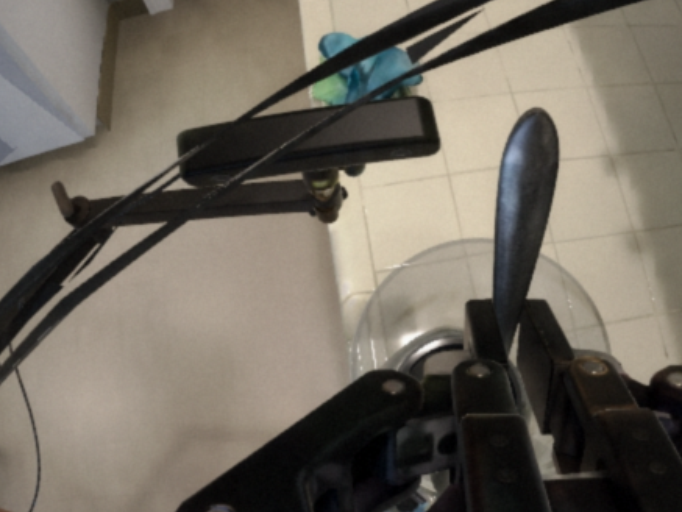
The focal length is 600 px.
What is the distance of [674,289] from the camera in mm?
660

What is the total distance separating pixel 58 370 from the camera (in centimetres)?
165.5

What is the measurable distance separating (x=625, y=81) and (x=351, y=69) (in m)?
0.390

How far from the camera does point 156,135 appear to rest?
1.879m

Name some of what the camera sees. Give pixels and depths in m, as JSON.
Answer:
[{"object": "metal spoon", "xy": [512, 247], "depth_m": 0.142}]

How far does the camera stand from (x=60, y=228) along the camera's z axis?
5.929 ft

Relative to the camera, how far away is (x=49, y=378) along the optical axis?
1651 mm

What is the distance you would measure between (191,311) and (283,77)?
810 millimetres

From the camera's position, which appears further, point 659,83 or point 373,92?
point 659,83

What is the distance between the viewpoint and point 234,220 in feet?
5.740

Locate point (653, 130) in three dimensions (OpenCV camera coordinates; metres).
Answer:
(0.425, -0.182, 0.733)

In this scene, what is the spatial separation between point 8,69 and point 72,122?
330 millimetres

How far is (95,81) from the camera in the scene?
1.830m

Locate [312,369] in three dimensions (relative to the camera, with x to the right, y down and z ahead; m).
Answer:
(-0.078, 0.303, 1.587)

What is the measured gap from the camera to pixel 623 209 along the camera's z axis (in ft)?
2.295

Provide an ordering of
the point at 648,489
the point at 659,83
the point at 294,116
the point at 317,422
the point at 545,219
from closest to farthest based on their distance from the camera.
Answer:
the point at 648,489
the point at 317,422
the point at 545,219
the point at 294,116
the point at 659,83

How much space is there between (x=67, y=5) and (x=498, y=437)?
1958 millimetres

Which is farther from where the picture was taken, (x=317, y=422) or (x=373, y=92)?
(x=317, y=422)
